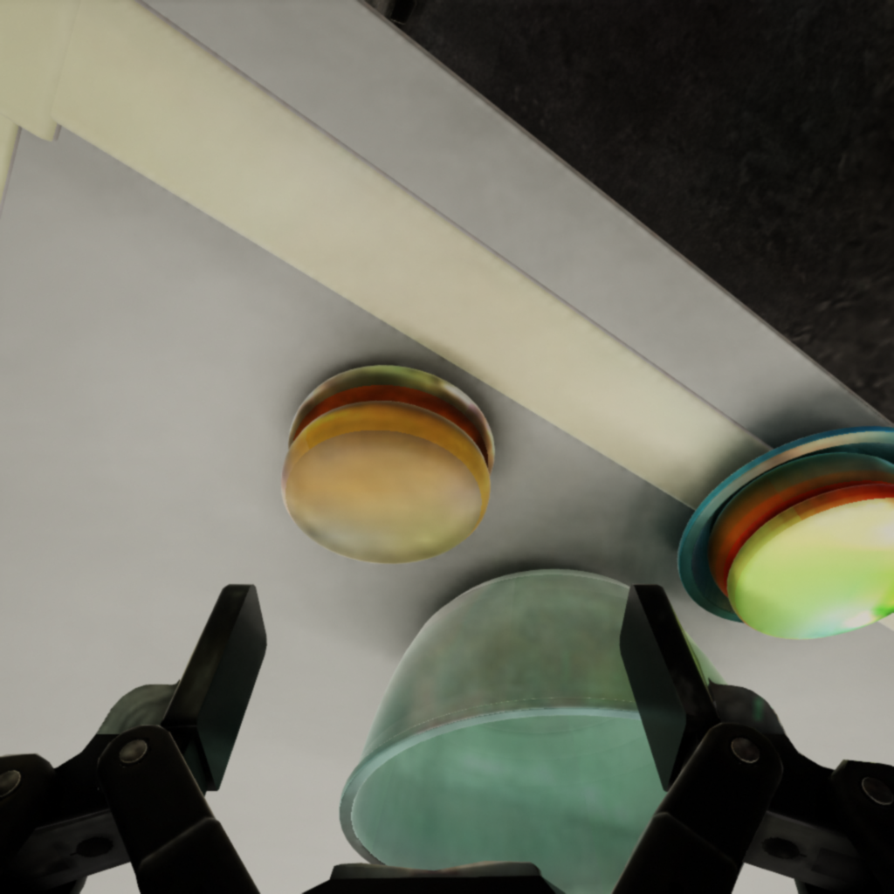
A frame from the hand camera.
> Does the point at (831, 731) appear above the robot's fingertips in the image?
no
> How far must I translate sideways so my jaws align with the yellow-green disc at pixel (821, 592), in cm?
13.1 centimetres right
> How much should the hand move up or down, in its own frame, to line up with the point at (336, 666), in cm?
13.5 centimetres down
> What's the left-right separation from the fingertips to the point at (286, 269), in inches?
1.8 inches left
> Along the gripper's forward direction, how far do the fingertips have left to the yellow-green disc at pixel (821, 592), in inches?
1.5 inches
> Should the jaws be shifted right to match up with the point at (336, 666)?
no
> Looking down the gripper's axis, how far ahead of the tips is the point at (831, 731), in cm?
10.3 centimetres
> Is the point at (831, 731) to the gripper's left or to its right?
right
